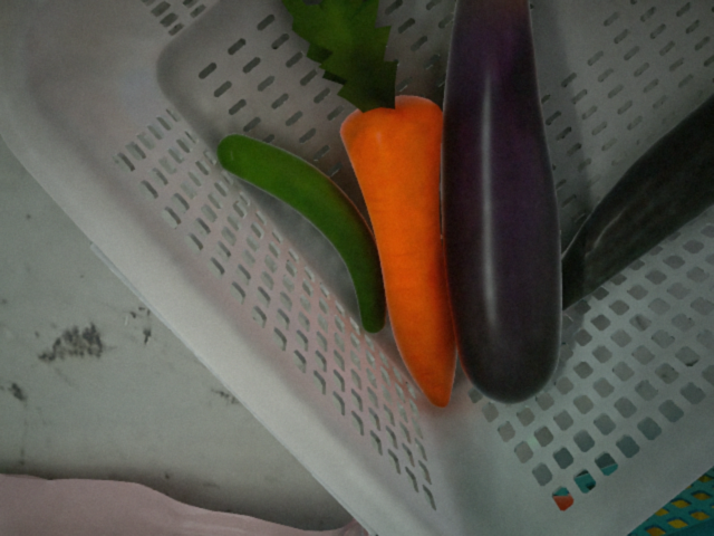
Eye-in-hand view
The segment joining the dark purple eggplant at (520, 333) and the orange carrot at (389, 180) has a length of 7.9 centimetres.
The camera sees the white plastic basket at (63, 101) at a depth of 19.9 centimetres.
In camera coordinates, the orange carrot at (389, 180) has a depth of 27.4 centimetres.
From where the picture was taken, the dark purple eggplant at (520, 333) is about 28.7 centimetres away.
